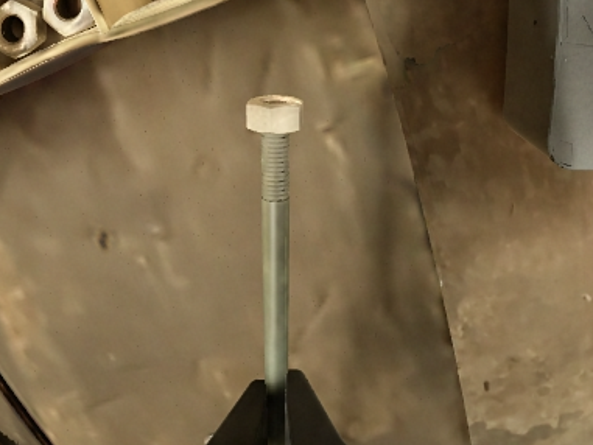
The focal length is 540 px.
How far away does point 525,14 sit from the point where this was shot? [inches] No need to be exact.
30 inches.
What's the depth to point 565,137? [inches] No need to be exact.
28 inches.
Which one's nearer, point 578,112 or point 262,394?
Point 262,394.
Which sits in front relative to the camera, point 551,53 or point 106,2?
Point 106,2.
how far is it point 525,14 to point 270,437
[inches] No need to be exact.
33 inches.
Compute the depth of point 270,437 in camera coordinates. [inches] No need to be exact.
4 inches.
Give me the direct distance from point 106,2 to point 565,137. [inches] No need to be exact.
30 inches.
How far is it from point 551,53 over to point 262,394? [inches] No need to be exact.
29 inches.
